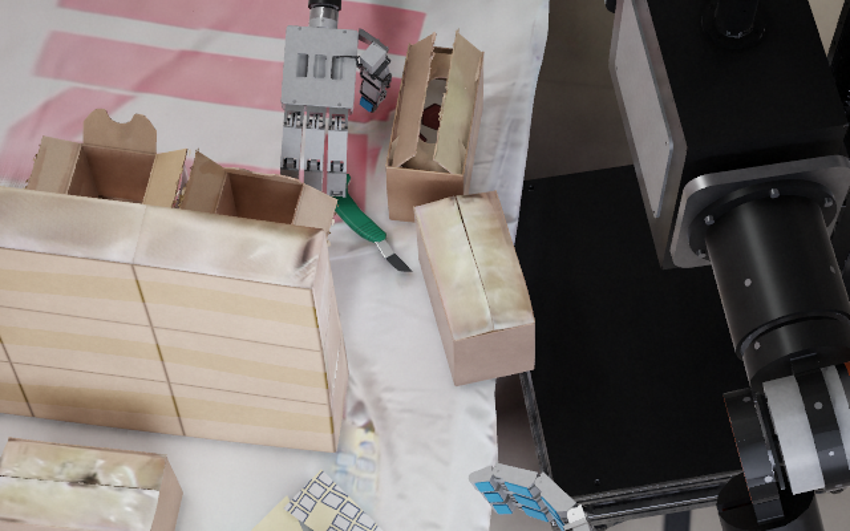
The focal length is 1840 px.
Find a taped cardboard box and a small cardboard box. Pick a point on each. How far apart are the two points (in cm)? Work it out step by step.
Taped cardboard box: pixel (446, 240), depth ≈ 247.3 cm
Small cardboard box: pixel (449, 153), depth ≈ 252.9 cm
Difference across the image ≈ 12.1 cm
Depth difference = 252.9 − 247.3 = 5.6 cm
Total distance = √(difference across the image² + depth difference²) = √(12.1² + 5.6²) = 13.3 cm
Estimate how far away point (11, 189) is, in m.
2.197
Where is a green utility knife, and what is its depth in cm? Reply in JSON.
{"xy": [344, 213], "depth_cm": 265.2}
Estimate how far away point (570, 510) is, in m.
2.126
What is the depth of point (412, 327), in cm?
258.2
